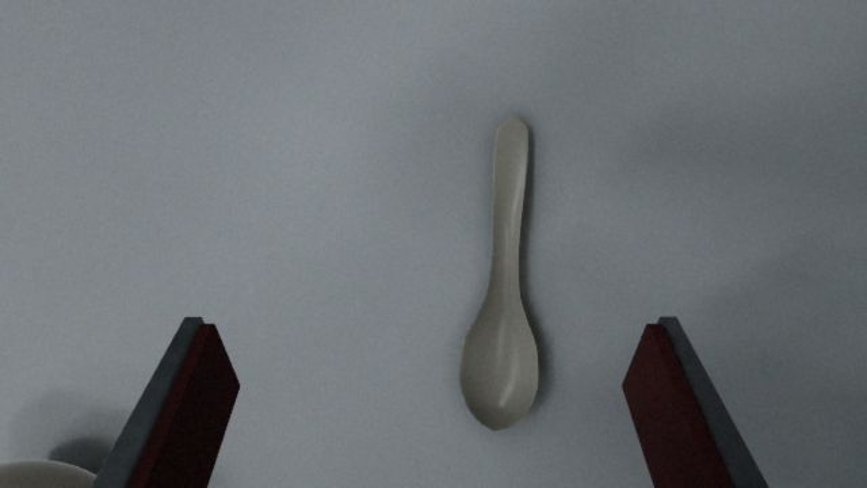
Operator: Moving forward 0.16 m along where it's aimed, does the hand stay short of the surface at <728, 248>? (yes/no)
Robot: No
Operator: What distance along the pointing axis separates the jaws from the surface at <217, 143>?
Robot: About 0.160 m
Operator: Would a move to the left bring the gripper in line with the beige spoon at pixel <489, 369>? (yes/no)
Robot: No
